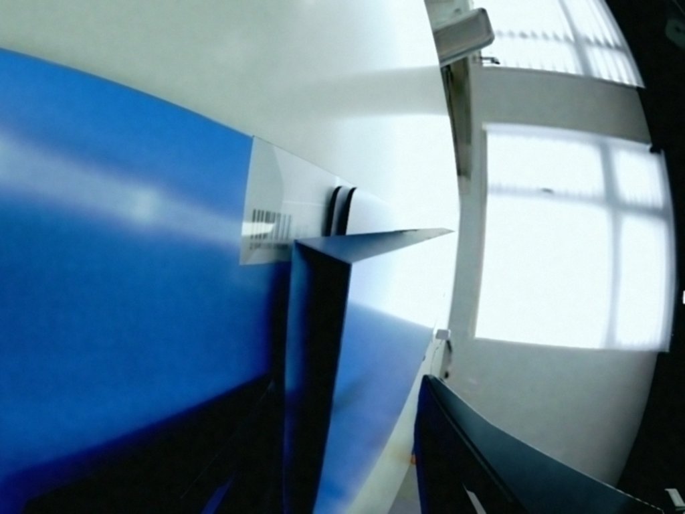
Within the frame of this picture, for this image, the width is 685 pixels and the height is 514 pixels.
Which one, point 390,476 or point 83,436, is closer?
point 83,436

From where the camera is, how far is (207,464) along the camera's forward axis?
42mm

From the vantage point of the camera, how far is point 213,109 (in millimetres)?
81

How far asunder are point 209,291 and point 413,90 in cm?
37.2

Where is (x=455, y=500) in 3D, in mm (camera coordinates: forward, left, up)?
(62, -31, -67)

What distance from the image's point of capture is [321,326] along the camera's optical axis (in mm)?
101

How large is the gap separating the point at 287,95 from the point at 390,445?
0.51 m

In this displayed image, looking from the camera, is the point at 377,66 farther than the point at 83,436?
Yes

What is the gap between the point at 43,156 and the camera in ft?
0.09

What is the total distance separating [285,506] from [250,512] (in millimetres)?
53

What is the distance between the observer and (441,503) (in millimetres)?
61

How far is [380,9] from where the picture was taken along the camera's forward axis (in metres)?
0.21

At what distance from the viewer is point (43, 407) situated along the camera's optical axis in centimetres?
2.9

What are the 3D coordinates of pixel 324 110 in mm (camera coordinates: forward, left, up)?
(144, 9, 75)

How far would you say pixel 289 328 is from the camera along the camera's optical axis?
83mm

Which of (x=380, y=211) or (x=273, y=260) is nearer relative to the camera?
(x=273, y=260)

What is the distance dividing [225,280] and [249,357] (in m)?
0.03
